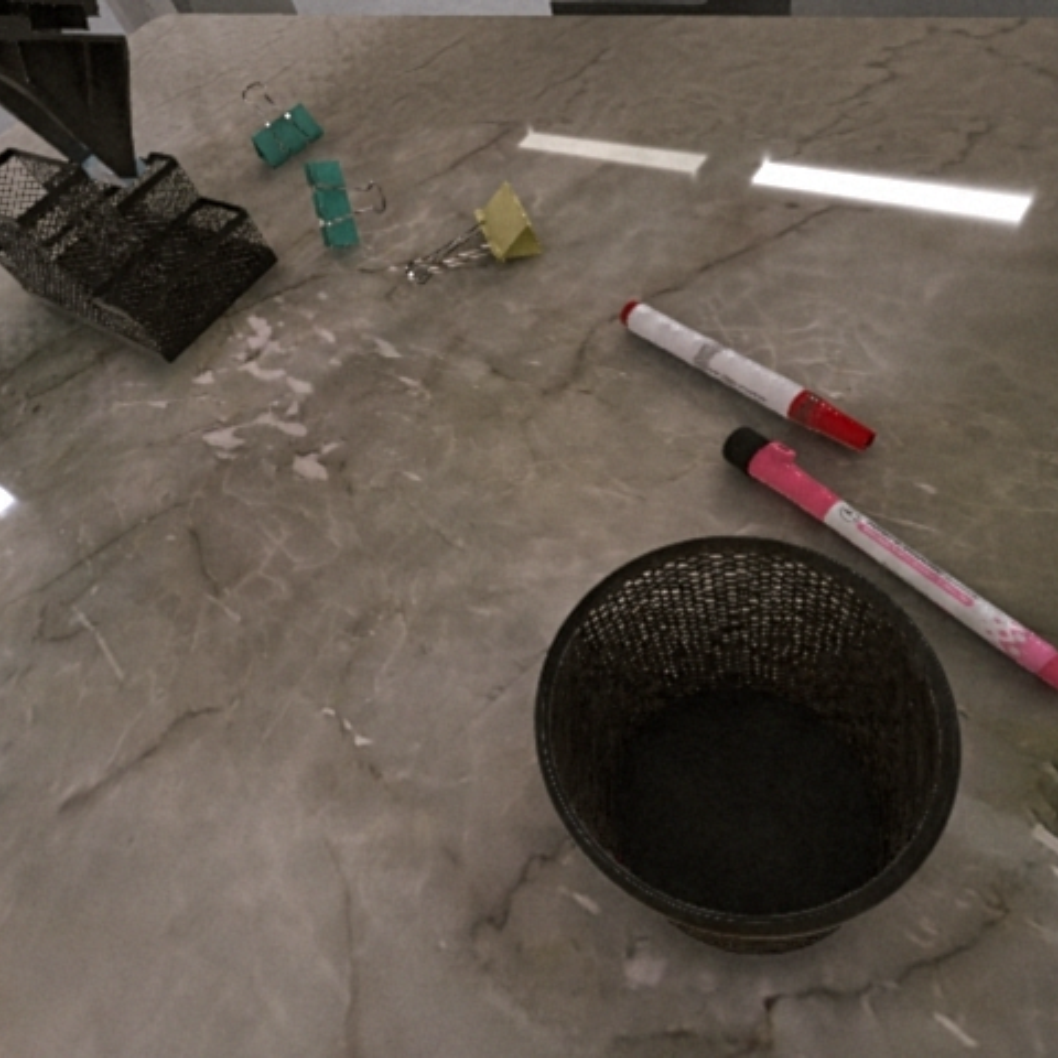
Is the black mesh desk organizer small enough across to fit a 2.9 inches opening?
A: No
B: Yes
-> A
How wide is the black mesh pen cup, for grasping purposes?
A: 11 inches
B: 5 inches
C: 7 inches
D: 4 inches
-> D
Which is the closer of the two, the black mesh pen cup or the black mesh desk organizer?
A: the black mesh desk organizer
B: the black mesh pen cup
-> B
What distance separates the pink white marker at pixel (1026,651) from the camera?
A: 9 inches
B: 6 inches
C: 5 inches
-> A
